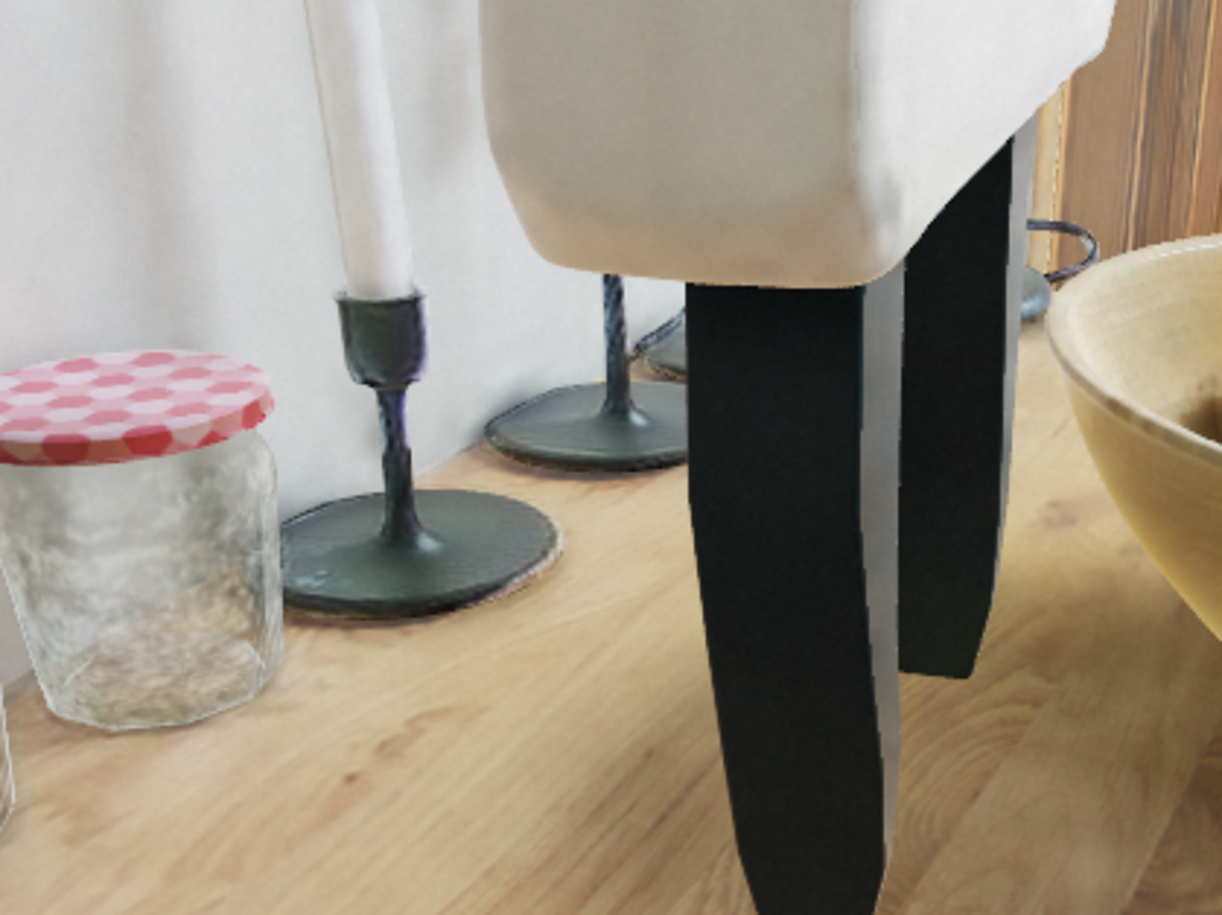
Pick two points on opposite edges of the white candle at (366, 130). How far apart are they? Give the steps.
Actual span ≈ 2.2 cm
Edge pixels: (324, 136), (393, 127)
Apparent span = sqrt((393 - 324)^2 + (136 - 127)^2) = 70 px
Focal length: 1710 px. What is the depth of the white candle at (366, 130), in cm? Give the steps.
Depth = focal length * actual span / apparent span = 1710 * 2.2 / 70 = 53.7 cm
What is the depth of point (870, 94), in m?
0.137
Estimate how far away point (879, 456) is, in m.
0.196
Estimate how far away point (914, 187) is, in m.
0.150
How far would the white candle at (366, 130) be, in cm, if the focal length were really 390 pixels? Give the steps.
Depth = focal length * actual span / apparent span = 390 * 2.2 / 70 = 12.3 cm
